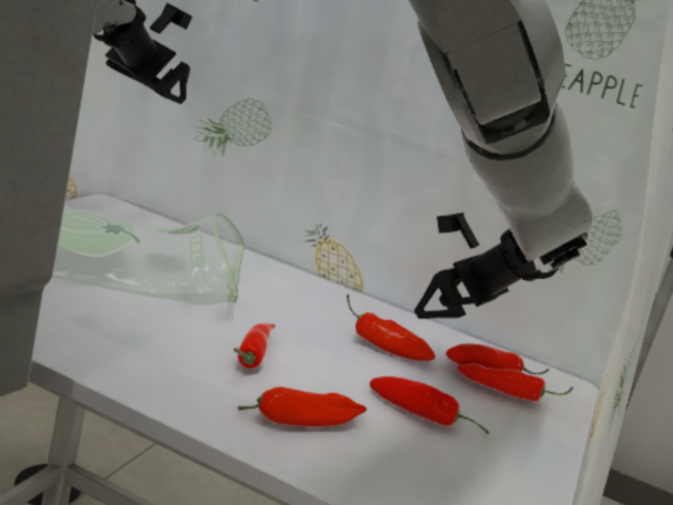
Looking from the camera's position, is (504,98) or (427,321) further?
(427,321)

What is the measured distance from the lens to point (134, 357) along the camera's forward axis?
100.9cm

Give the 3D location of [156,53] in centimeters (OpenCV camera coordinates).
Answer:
(-28.8, -31.8, 128.7)

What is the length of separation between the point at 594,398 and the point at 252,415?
582mm

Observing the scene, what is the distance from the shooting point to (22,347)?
2.644 feet

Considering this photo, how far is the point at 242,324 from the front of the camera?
118.2 cm

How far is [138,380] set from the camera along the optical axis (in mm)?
959

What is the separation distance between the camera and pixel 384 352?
47.80 inches

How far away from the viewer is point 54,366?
3.091 ft

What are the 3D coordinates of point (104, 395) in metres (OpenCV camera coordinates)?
(-0.260, 0.160, 0.914)

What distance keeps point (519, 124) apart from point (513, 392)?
1.789ft

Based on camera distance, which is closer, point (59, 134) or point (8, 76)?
point (8, 76)

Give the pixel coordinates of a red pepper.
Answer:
(403, 339)

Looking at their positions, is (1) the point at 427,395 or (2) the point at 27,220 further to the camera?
(1) the point at 427,395

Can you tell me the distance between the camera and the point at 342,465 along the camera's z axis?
0.90m

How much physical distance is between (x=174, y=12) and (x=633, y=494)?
198.2cm

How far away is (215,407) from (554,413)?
508 millimetres

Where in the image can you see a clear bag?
(96, 249)

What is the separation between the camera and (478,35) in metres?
0.61
